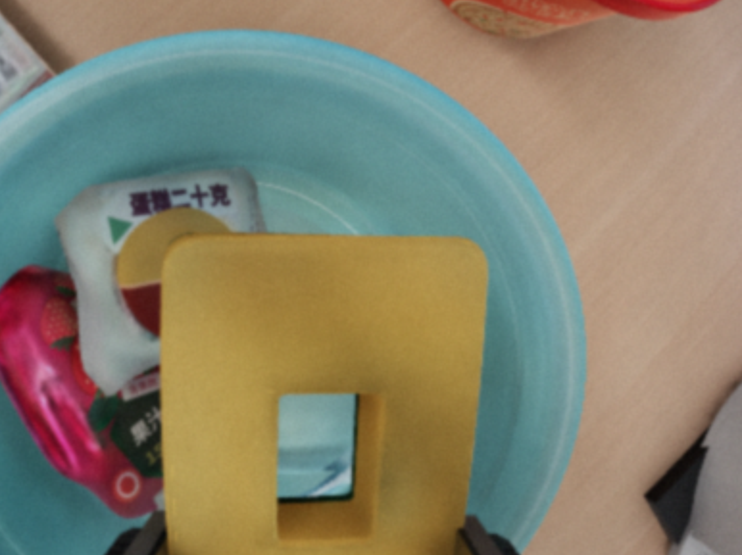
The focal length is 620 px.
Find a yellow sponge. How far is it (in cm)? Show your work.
Location: (379, 554)
Opposite edges: (161, 451), (472, 451)
Size in pixels = 472 - 161 = 311 px
Actual size ~ 6.6 cm
Depth = focal length * actual size / size in pixels = 620 * 6.6 / 311 = 13.2 cm
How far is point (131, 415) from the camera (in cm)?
24.1
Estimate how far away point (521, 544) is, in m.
0.216
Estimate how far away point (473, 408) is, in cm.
12.8
